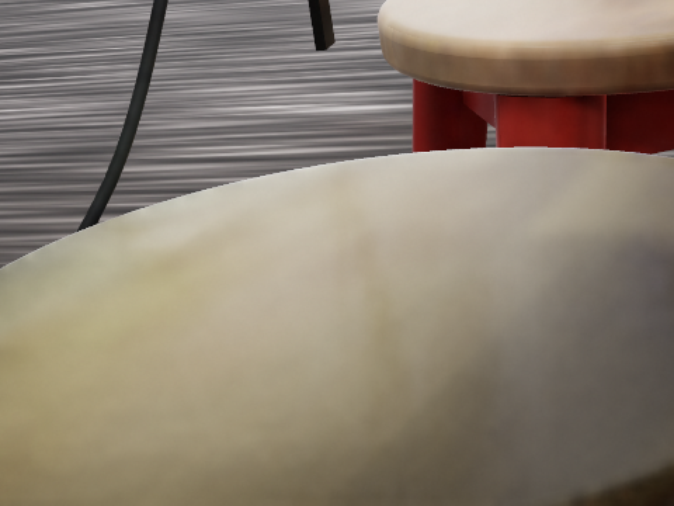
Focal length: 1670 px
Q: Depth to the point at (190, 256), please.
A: About 61.3 centimeters.
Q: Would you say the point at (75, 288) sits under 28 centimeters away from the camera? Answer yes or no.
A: No.
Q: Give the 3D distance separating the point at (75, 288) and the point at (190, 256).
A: About 4.4 centimeters.
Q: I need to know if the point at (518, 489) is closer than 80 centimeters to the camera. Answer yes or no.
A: Yes.
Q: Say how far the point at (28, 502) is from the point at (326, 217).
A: About 21.9 centimeters.
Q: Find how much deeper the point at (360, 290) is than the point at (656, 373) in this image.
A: About 9.2 centimeters.
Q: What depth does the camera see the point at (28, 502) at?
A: About 44.5 centimeters.
